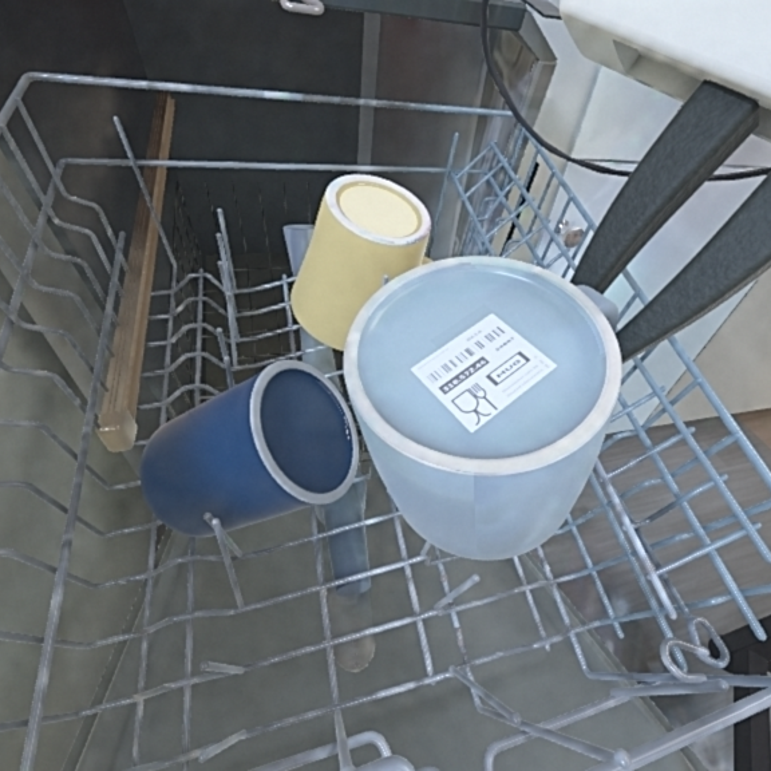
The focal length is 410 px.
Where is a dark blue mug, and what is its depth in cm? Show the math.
Position in the image: (204, 455)
Edge pixels: (229, 389), (266, 520)
Size in the image = sqrt((266 - 229)^2 + (520 - 389)^2) = 136 px
Physical size ≈ 7.5 cm
Depth = focal length * physical size / size in the image = 410 * 7.5 / 136 = 22.6 cm
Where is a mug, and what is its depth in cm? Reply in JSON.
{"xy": [498, 461], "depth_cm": 9.3}
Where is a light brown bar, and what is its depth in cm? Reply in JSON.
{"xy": [118, 407], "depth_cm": 29.1}
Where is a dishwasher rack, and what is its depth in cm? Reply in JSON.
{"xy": [341, 580], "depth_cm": 26.4}
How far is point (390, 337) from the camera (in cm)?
12.0
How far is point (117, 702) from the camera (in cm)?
22.4
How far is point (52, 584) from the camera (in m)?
0.424
